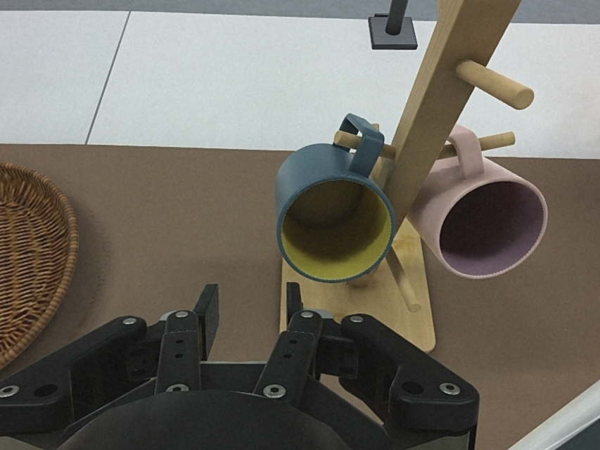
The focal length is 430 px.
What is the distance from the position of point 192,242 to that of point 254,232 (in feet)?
0.246

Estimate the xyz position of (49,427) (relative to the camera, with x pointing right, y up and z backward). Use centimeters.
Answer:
(-6.6, -5.4, -11.0)

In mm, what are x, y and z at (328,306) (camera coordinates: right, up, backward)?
(30, -87, -455)

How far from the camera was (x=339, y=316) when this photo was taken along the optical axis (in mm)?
450

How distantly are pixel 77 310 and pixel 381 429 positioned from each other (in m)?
0.430

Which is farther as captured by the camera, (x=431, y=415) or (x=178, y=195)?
(x=178, y=195)

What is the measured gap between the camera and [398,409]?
0.115 meters

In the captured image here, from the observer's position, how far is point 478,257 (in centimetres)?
34.1

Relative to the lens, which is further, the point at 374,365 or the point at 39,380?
the point at 374,365

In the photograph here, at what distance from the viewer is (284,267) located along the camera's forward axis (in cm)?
47.5

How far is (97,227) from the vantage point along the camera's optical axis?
50.0 centimetres

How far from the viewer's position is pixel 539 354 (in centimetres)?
45.6

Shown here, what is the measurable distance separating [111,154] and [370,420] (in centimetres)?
54.3

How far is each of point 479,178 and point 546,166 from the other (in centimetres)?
36.9

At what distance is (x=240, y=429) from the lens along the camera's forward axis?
67 millimetres

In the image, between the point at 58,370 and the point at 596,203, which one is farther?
the point at 596,203

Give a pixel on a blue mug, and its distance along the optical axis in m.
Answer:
[343, 230], 0.364 m

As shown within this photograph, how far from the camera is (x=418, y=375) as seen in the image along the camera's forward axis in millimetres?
124
